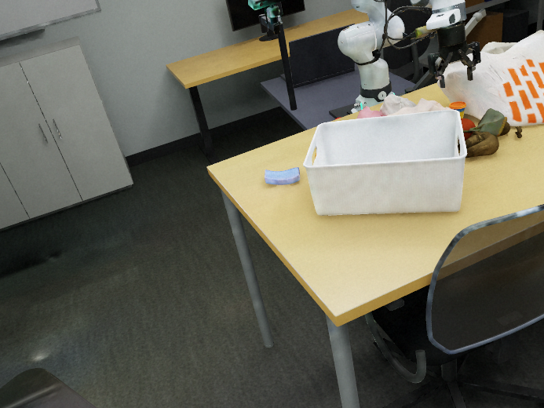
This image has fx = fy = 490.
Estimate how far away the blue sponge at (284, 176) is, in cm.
151.2
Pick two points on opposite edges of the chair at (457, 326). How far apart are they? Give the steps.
Real size ≈ 40.0 cm
Edge pixels: (368, 326), (527, 326)
Size in pixels = 527 - 368 = 159 px
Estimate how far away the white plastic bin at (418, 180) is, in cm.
115.7
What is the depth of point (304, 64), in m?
2.610
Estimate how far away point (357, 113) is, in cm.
185.9
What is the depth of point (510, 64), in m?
1.526
